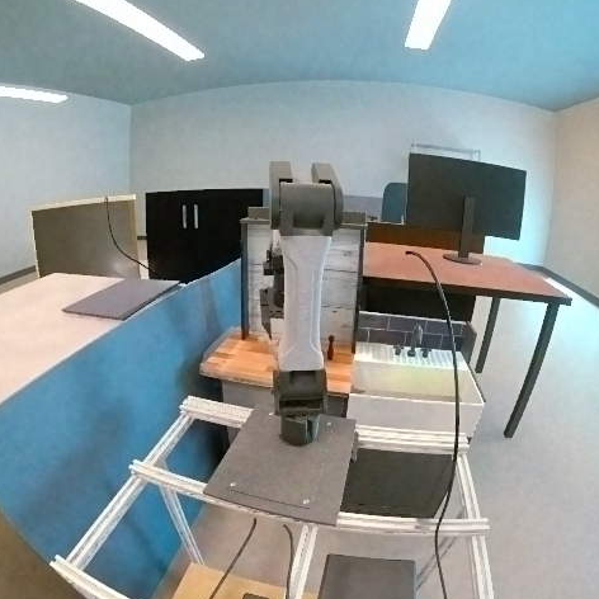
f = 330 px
Distance of the laptop at pixel 112,297 relative to point 594,444 in cm? Tell me briefly. Answer: Close to 213.0 centimeters.
Distance of point 69,248 relative to point 281,293 in cm? Tell me briefly. Answer: Close to 162.8 centimeters.
Distance of point 229,543 relative to point 251,391 in cm? Tell me briefly. Answer: Close to 53.1 centimeters.
Distance of point 260,421 relative to point 116,515 in cm? Tell me briefly. Answer: Close to 29.6 centimeters.
How far back from the lens is point 69,248 in cm? Tell me briefly. Answer: Looks like 162.5 centimeters.
which of point 116,515 and point 251,391 does the camera see from farther away
Tell me briefly. Answer: Farther: point 251,391
